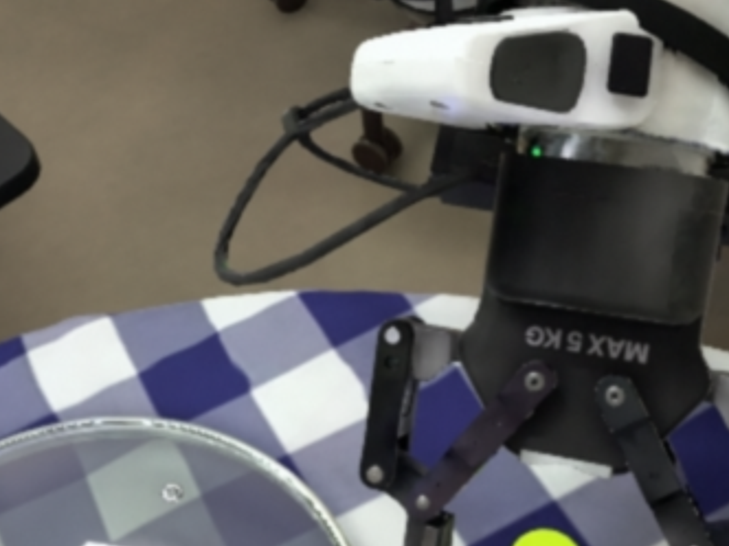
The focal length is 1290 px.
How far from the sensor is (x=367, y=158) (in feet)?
5.654

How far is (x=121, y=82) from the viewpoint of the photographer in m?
1.935

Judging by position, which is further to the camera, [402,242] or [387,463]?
[402,242]

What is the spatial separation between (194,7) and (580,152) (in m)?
1.710

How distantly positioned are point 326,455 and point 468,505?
69 mm

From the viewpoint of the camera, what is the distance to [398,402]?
0.434 metres

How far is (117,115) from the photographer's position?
1.887m

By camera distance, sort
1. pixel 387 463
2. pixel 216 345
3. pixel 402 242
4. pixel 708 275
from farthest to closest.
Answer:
pixel 402 242 > pixel 216 345 > pixel 387 463 > pixel 708 275

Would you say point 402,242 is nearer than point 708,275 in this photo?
No

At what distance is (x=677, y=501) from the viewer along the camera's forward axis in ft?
1.352

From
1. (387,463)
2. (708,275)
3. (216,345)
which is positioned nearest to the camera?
(708,275)

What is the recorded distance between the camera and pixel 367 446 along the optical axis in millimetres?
437

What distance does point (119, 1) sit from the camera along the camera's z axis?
2068 millimetres

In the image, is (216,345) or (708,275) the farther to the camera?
(216,345)

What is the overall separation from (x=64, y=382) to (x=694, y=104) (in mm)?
348

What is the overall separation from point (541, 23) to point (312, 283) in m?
1.269

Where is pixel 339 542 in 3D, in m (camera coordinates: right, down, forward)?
(-0.010, 0.111, 0.527)

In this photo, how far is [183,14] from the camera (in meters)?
2.027

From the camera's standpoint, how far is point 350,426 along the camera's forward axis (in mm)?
579

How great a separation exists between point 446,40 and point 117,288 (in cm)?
134.7

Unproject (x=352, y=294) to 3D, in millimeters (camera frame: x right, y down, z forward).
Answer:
(-6, 11, 631)

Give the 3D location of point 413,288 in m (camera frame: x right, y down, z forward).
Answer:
(0.061, 0.019, 1.607)

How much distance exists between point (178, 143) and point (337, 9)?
0.349 meters
